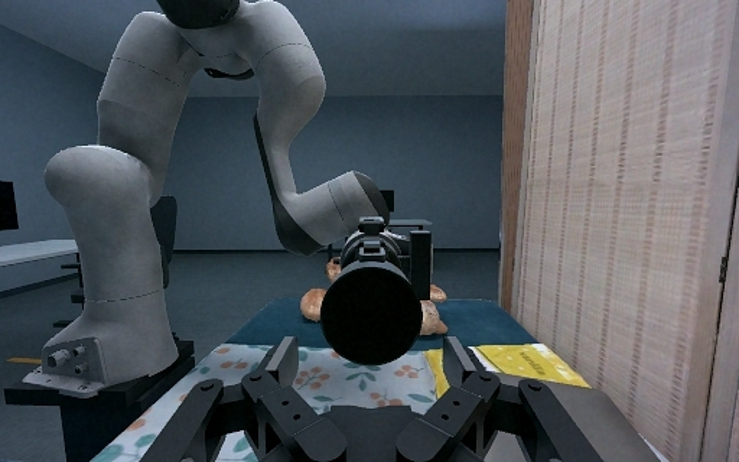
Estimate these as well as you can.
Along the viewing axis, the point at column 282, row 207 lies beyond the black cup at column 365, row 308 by 177 millimetres.
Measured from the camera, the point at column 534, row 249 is 824 millimetres away.
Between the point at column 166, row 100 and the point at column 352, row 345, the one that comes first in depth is the point at column 352, row 345.
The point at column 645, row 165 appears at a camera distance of 524 millimetres.
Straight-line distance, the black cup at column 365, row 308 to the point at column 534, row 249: 700 millimetres.
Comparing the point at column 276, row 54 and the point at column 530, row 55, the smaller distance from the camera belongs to the point at column 276, row 54.
